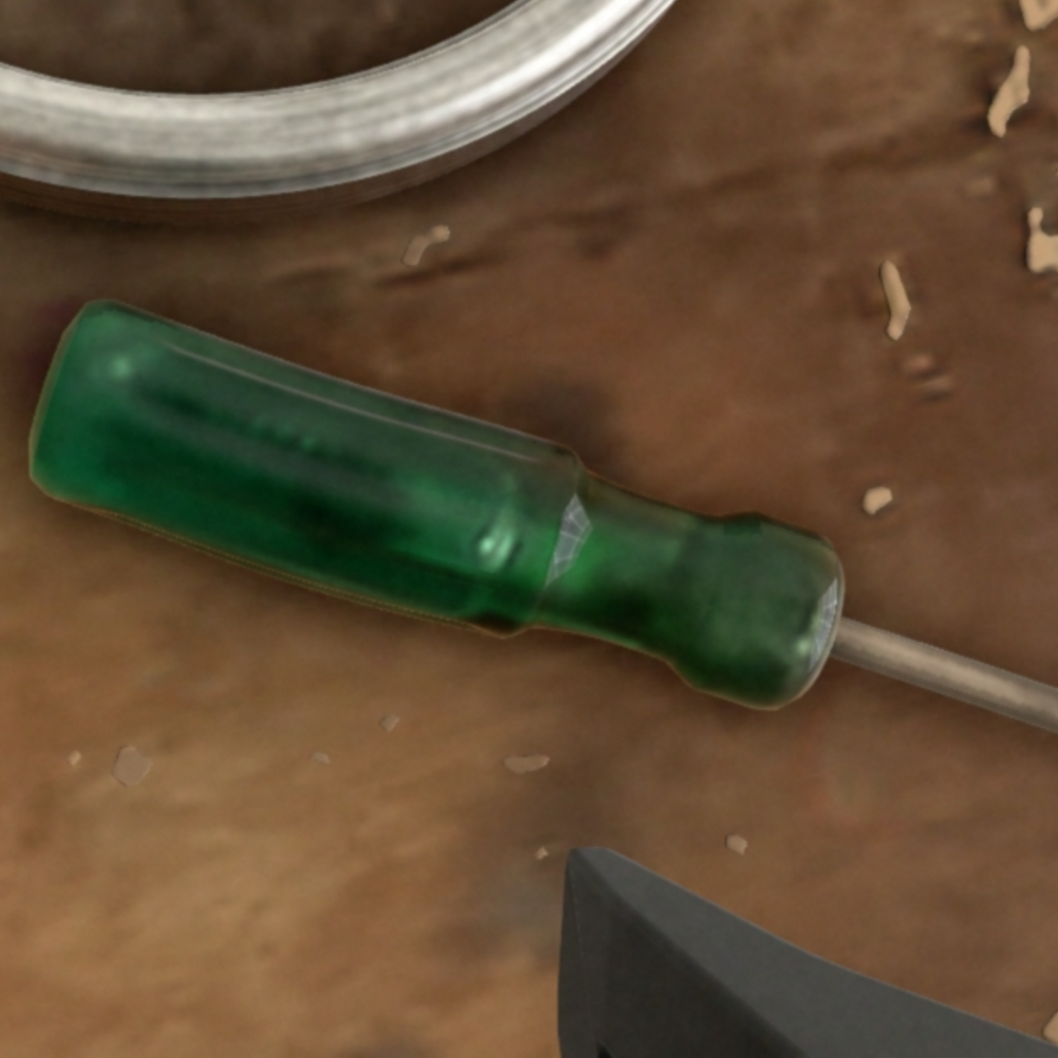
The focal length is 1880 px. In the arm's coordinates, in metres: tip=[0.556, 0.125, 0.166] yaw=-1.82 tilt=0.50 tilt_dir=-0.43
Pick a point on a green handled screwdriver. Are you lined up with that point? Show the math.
Green handled screwdriver: at (119, 419)
Going straight down, the gripper lands at: (174, 849)
Error right in the image ≈ -0.008 m
Error up in the image ≈ 0.049 m
Image right, in the arm's axes = (cos(yaw), sin(yaw)) = (cos(-1.82), sin(-1.82)) = (-0.247, -0.969)
Image up, in the arm's axes = (-sin(yaw), cos(yaw)) = (0.969, -0.247)
Move = error right * image right + error up * image up = -0.008 * (-0.247, -0.969) + 0.049 * (0.969, -0.247) = (0.049, -0.004) m
Target = tip + move = (0.556, 0.125) + (0.049, -0.004) = (0.605, 0.121) m
Distance to move = sqrt(0.049^2 + (-0.004)^2) = 0.049 m
Lined up (within 0.02 m)? 0.049 >= 0.02, so no
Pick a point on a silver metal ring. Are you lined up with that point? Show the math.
Silver metal ring: at (95, 139)
Going straight down, the gripper lands at: (174, 849)
Error right in the image ≈ -0.011 m
Error up in the image ≈ 0.082 m
Image right, in the arm's axes = (cos(yaw), sin(yaw)) = (cos(-1.82), sin(-1.82)) = (-0.247, -0.969)
Image up, in the arm's axes = (-sin(yaw), cos(yaw)) = (0.969, -0.247)
Move = error right * image right + error up * image up = -0.011 * (-0.247, -0.969) + 0.082 * (0.969, -0.247) = (0.082, -0.010) m
Target = tip + move = (0.556, 0.125) + (0.082, -0.010) = (0.638, 0.115) m
Distance to move = sqrt(0.082^2 + (-0.010)^2) = 0.083 m
Lined up (within 0.02 m)? 0.083 >= 0.02, so no
